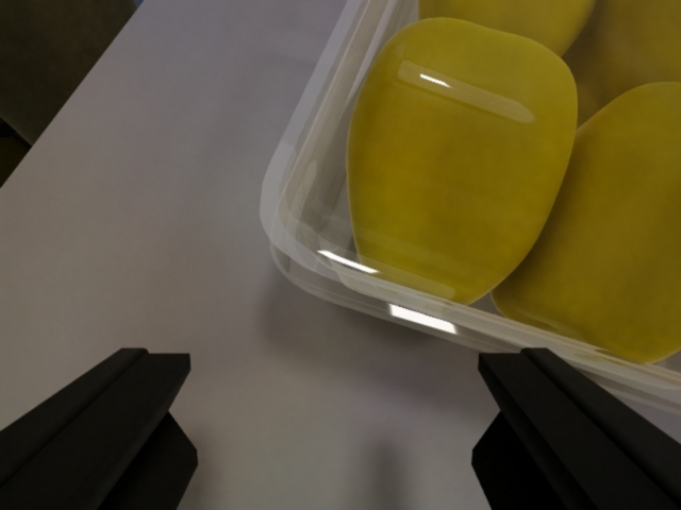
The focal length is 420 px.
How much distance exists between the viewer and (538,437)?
0.05 metres

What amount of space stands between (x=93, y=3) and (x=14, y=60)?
69mm

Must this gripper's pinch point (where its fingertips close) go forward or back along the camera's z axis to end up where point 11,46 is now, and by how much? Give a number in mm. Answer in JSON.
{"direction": "forward", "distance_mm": 216}

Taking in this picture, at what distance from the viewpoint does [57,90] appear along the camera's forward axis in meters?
0.33

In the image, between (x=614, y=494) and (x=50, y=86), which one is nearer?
(x=614, y=494)

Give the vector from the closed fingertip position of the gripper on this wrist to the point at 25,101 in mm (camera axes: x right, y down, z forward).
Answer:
(-250, -149, 259)

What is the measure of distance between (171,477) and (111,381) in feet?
0.06

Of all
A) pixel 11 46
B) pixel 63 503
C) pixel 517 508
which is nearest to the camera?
pixel 63 503

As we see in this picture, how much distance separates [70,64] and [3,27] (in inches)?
1.80

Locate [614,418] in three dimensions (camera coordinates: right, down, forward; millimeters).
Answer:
(33, 20, 51)

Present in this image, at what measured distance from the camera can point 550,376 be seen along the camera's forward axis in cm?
6.3

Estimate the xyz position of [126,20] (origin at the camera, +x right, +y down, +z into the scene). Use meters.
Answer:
(-0.177, -0.193, 0.347)

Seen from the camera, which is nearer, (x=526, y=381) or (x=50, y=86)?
(x=526, y=381)

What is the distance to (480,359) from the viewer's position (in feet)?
0.23

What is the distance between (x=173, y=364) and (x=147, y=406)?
0.01 metres

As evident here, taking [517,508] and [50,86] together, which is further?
[50,86]

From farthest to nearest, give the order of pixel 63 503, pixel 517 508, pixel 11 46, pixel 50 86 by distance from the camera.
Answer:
pixel 50 86 > pixel 11 46 > pixel 517 508 > pixel 63 503

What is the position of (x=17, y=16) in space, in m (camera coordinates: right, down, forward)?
(-0.214, -0.158, 0.279)

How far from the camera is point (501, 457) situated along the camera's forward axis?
0.221 ft

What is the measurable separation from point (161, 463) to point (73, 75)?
1.195ft

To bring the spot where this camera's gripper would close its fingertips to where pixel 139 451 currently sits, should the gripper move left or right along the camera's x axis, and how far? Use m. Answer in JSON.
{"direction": "left", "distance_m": 0.029}

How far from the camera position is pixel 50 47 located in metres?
0.30

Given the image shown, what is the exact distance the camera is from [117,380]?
62 millimetres

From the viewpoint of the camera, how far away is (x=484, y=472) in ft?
0.23

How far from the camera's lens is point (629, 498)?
1.56 inches

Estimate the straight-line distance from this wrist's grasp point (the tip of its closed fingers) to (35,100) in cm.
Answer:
38.5
